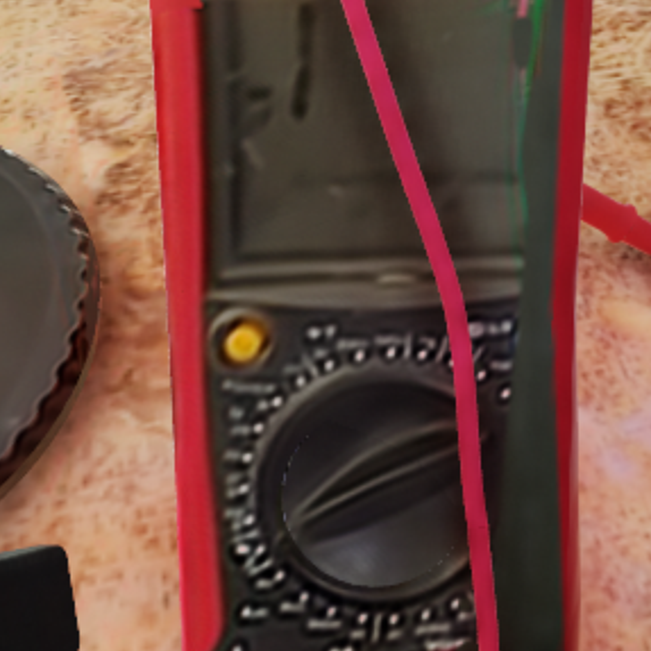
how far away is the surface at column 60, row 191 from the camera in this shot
Around 0.244 m.

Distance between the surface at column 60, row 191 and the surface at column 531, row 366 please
Around 0.171 m.

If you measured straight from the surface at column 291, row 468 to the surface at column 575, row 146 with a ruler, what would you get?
Around 0.076 m.

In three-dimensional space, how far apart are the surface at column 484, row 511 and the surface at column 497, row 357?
Around 0.027 m.

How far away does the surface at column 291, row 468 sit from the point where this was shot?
Around 0.133 m.

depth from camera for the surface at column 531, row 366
Around 0.128 m.

